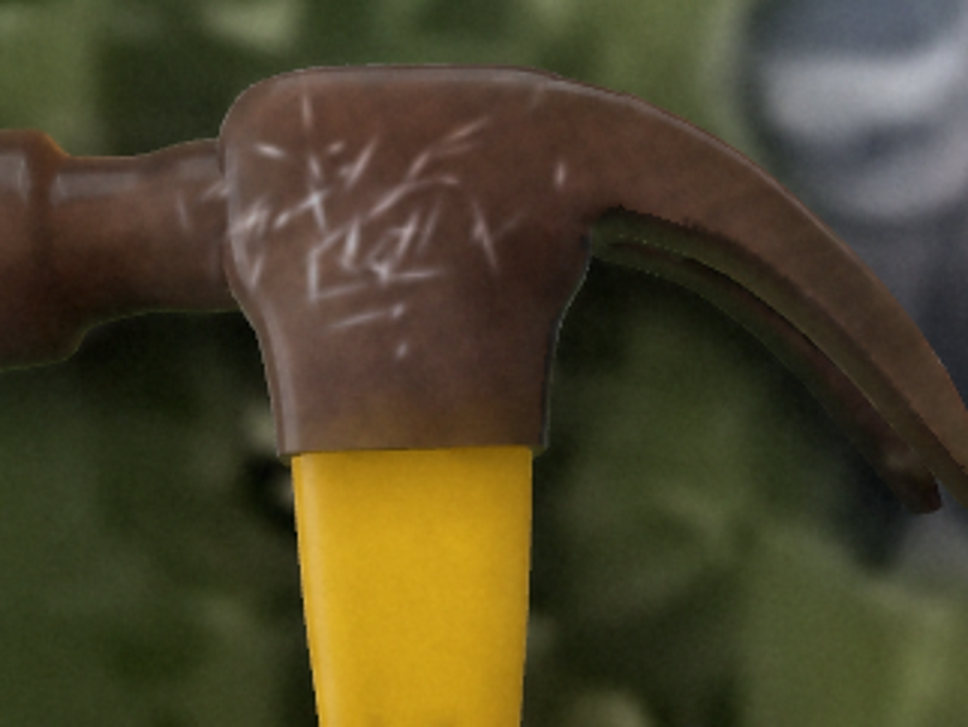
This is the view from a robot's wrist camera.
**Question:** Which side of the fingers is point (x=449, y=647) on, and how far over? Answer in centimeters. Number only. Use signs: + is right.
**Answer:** 0.4

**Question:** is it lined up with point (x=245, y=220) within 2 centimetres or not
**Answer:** no

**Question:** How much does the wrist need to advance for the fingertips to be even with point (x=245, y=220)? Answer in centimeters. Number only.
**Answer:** 4.2

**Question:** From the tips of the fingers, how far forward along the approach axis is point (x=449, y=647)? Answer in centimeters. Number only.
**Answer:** 1.0

